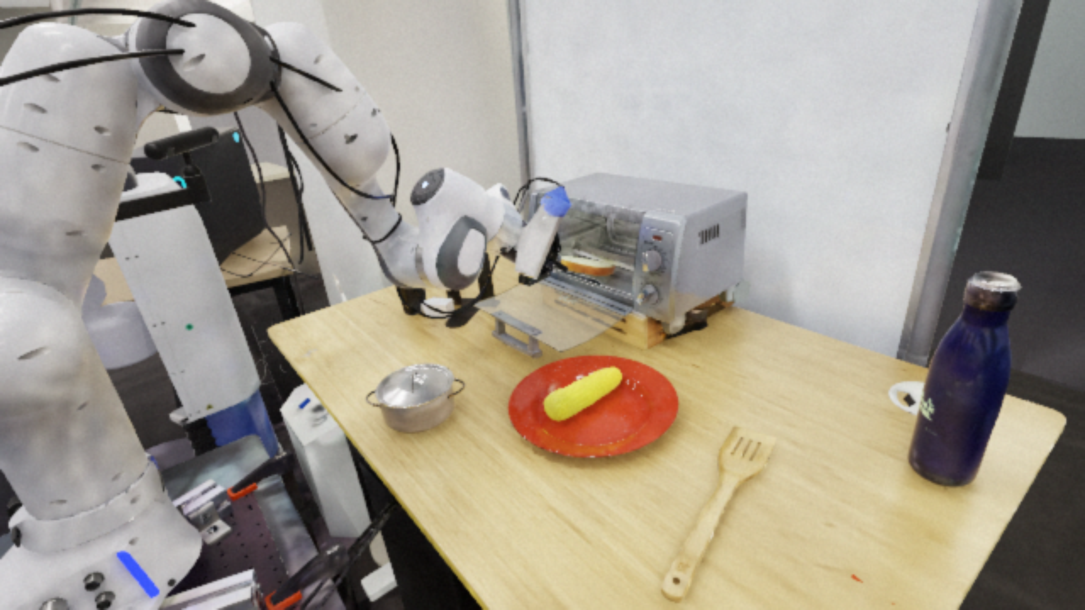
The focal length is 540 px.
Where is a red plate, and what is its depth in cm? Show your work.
Location: (636, 397)
Edges: (508, 406), (677, 406)
Apparent size = 677 − 508 = 169 px
Actual size ≈ 25.2 cm
Depth = focal length × actual size ÷ apparent size = 540 × 25.2 ÷ 169 = 80.5 cm
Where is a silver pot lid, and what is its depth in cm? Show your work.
Location: (395, 393)
Edges: (376, 395), (453, 375)
Apparent size = √((453 − 376)² + (395 − 375)²) = 80 px
Actual size ≈ 12.1 cm
Depth = focal length × actual size ÷ apparent size = 540 × 12.1 ÷ 80 = 81.7 cm
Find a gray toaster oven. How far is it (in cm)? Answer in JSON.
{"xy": [704, 243], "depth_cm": 93.5}
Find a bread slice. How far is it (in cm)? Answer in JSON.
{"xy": [607, 268], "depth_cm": 110.2}
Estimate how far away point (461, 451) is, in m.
0.784
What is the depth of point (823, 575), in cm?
55.9
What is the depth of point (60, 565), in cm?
57.7
